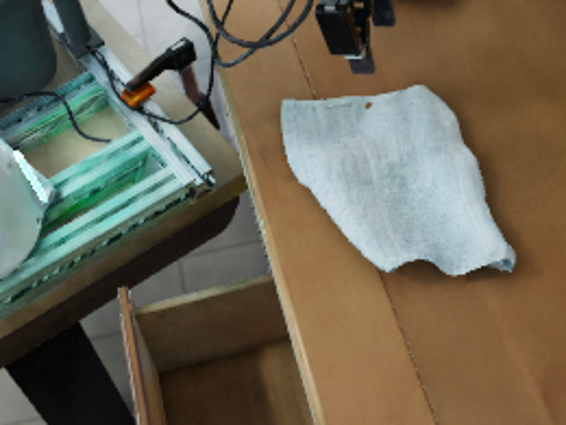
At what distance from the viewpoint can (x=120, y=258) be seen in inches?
39.65

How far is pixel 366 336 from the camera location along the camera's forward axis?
0.752 meters

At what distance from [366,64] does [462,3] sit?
0.208 metres

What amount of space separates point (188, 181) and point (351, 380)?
0.347 m

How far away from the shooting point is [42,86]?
1148 millimetres

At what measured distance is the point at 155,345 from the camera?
0.987 m

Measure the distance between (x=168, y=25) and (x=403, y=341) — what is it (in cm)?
174.0

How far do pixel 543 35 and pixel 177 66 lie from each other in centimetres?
41.7

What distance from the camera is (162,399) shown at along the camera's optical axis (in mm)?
1011

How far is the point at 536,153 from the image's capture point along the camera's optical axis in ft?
2.777

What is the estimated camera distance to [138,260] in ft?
3.408

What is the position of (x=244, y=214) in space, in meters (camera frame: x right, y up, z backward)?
(-0.083, -0.004, -1.938)

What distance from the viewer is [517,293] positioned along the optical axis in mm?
763

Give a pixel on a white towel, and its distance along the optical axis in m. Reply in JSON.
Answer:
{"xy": [416, 144], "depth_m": 0.848}

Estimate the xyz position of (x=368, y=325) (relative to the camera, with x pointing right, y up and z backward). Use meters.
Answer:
(0.069, -0.092, -0.758)
